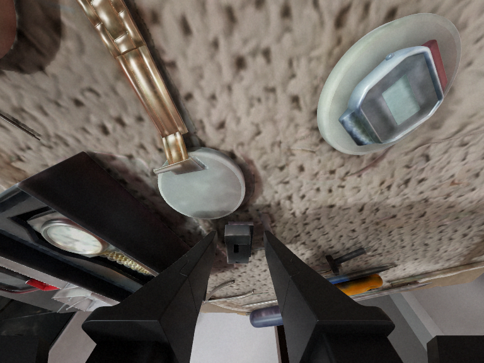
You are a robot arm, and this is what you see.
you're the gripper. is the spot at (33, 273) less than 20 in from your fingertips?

Yes.

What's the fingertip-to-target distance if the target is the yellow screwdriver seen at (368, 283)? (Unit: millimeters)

187 mm.

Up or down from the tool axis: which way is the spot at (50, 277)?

Down.

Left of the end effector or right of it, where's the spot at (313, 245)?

Right.

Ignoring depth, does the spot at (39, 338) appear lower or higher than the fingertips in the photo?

Lower.

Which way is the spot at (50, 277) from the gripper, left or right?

Left.

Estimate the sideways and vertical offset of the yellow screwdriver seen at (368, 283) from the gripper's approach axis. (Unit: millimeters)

Right 158 mm and down 99 mm.

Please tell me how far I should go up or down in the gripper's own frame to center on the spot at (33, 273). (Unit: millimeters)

Down 103 mm.

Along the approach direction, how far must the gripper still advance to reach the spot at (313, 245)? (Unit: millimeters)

18 mm.

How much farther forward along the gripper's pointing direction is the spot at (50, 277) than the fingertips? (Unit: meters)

0.038 m.

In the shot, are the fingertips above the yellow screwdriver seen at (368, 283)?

Yes.

